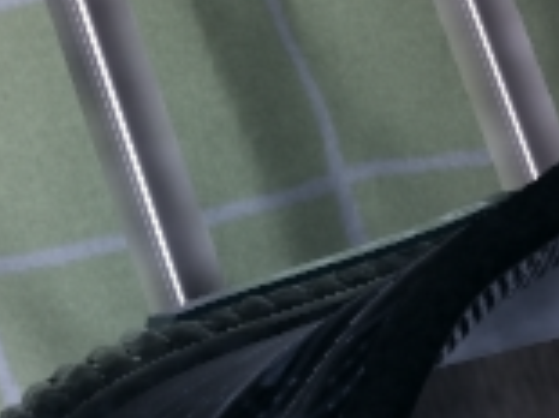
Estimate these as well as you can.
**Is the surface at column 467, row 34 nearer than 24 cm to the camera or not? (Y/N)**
N

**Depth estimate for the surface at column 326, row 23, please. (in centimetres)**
The depth is 40.8 cm.

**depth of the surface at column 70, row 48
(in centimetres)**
Depth: 31.8 cm.

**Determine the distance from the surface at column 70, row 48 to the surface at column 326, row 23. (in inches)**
Approximately 3.9 in.

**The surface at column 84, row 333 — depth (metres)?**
0.376 m or so.

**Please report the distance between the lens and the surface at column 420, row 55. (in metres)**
0.412 m from the camera.

